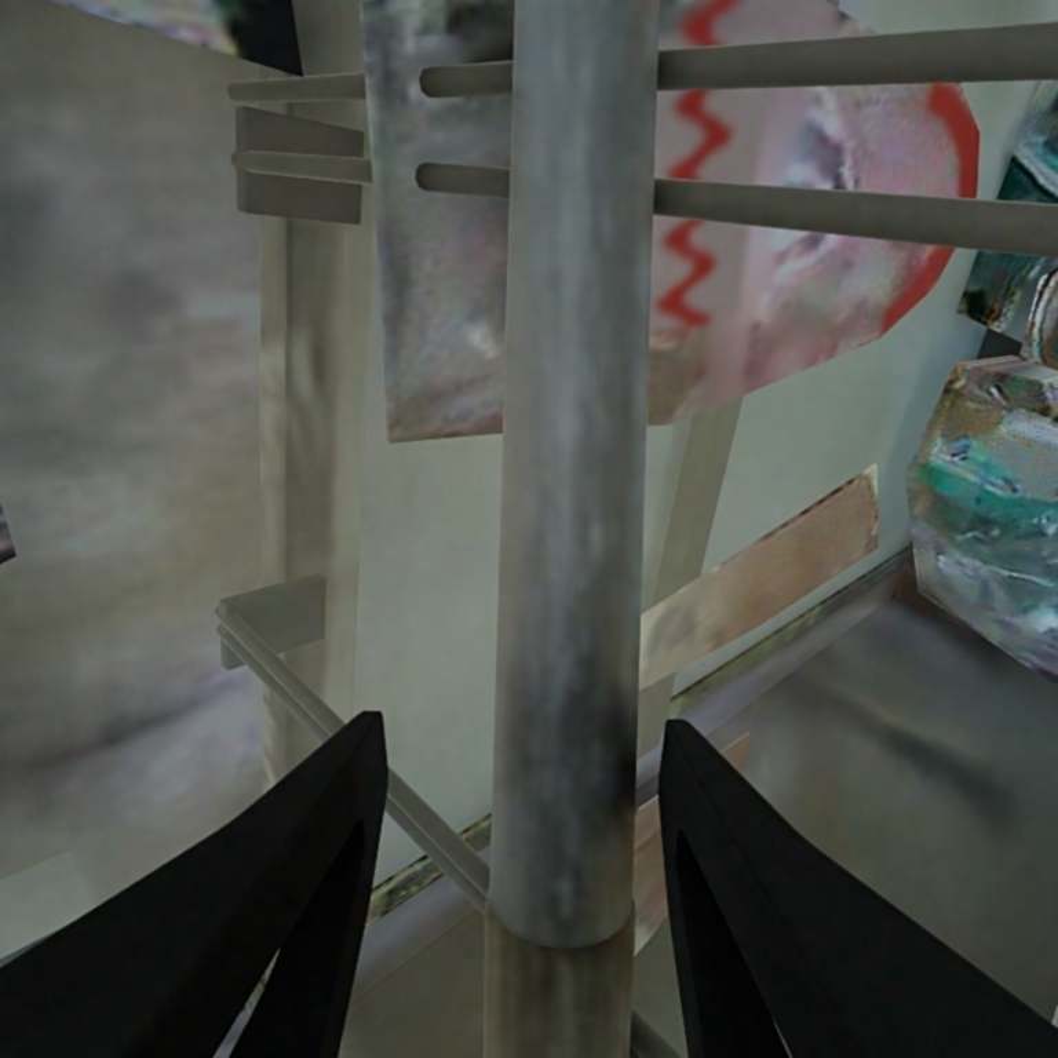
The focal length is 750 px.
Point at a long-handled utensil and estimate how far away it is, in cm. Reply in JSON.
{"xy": [554, 289], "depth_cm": 9.0}
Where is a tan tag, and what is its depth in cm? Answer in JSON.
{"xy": [686, 631], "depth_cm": 21.4}
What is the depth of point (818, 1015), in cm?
5.3
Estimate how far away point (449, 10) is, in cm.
12.9
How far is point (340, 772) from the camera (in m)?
0.086
